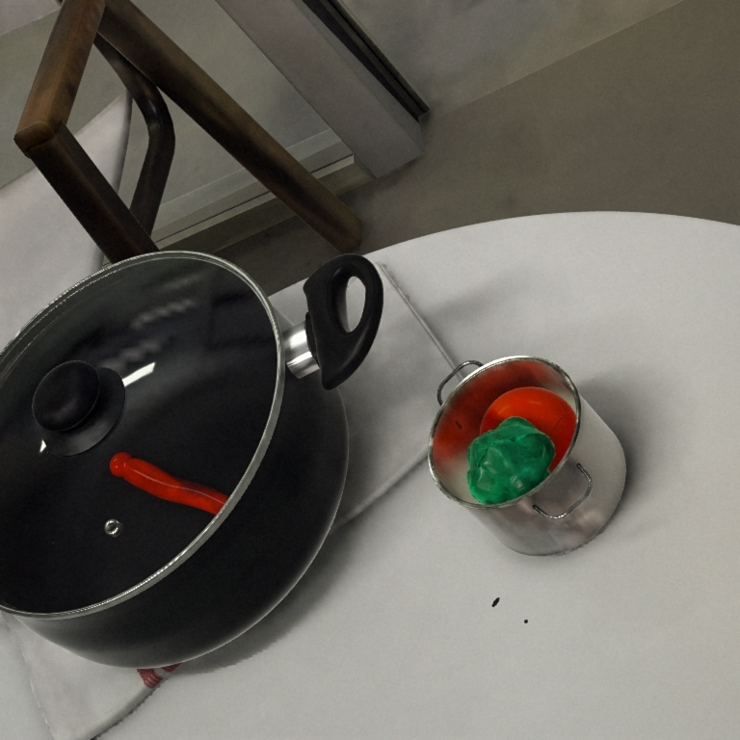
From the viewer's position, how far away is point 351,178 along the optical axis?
2.543m

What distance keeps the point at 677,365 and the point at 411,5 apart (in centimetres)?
147.0

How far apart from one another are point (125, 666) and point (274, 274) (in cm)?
126.4

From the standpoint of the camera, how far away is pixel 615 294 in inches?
52.22

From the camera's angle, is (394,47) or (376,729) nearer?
(376,729)

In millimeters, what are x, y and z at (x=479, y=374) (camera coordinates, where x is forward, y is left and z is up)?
(1259, -61, -2)

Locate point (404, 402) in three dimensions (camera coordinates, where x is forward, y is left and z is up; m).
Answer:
(1.359, -0.021, -0.019)

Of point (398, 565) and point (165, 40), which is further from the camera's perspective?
point (165, 40)

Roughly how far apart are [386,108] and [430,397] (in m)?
1.164

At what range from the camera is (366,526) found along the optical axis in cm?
133.6

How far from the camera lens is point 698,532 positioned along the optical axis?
121.1 centimetres

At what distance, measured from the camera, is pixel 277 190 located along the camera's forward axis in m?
2.407

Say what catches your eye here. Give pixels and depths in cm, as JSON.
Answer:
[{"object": "lid", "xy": [196, 401], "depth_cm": 127.6}, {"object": "steel pot", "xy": [569, 517], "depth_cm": 122.4}, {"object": "black pot", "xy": [273, 557], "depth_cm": 127.9}]

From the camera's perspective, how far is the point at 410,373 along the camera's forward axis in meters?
1.368

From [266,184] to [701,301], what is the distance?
3.802ft

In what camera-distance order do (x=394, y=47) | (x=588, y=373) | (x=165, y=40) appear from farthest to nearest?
(x=394, y=47)
(x=165, y=40)
(x=588, y=373)

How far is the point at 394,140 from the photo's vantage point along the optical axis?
2509 millimetres

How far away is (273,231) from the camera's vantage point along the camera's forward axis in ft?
8.516
